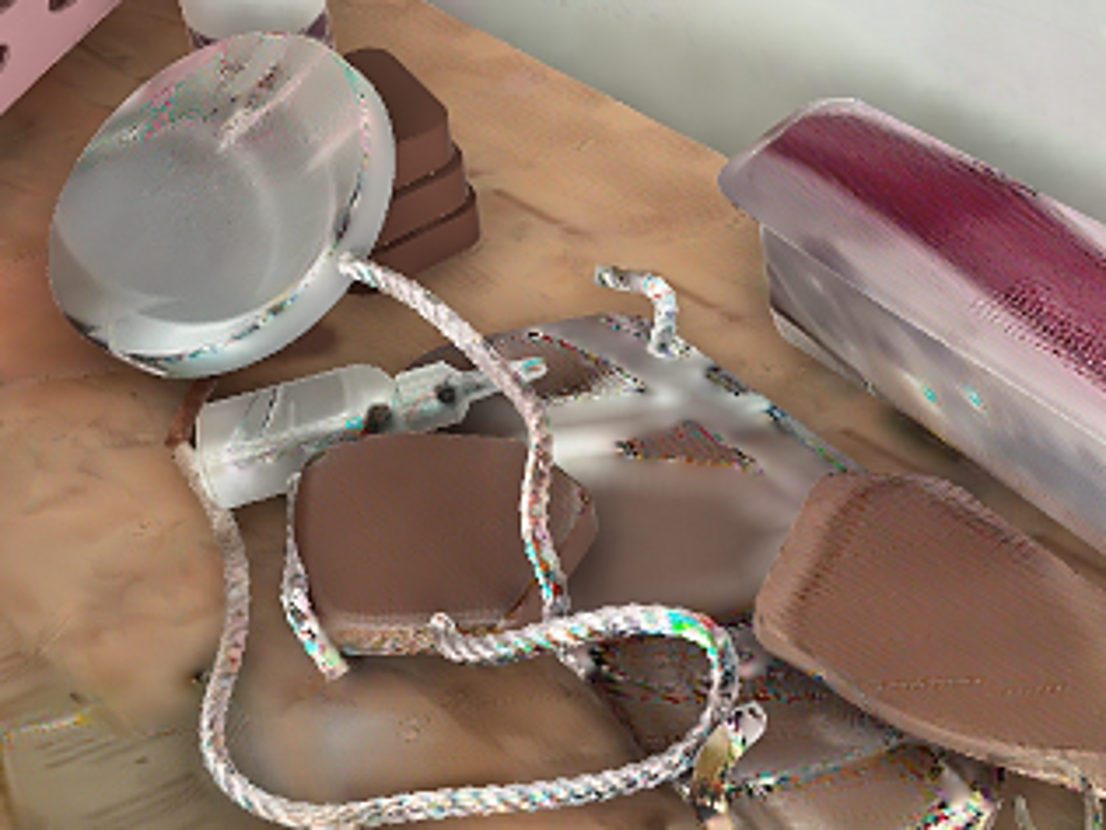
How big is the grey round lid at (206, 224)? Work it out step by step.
True size ≈ 10.8 cm
Opposite edges: (89, 342), (358, 73)
Size in the image = √((358 − 89)² + (342 − 73)²) = 380 px
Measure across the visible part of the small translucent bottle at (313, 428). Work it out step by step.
True size ≈ 7.2 cm
Opposite edges: (196, 462), (461, 386)
Size in the image = √((461 − 196)² + (462 − 386)²) = 276 px
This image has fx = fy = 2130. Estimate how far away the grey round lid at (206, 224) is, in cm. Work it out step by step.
Depth = focal length × true size / size in the image = 2130 × 10.8 / 380 = 60.5 cm
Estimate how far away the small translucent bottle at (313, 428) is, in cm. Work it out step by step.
Depth = focal length × true size / size in the image = 2130 × 7.2 / 276 = 55.6 cm
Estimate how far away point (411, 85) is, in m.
0.626
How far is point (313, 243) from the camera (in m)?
0.581
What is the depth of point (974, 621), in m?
0.512
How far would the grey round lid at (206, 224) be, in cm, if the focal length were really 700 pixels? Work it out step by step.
Depth = focal length × true size / size in the image = 700 × 10.8 / 380 = 19.9 cm
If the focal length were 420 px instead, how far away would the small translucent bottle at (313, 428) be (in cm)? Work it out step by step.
Depth = focal length × true size / size in the image = 420 × 7.2 / 276 = 11.0 cm
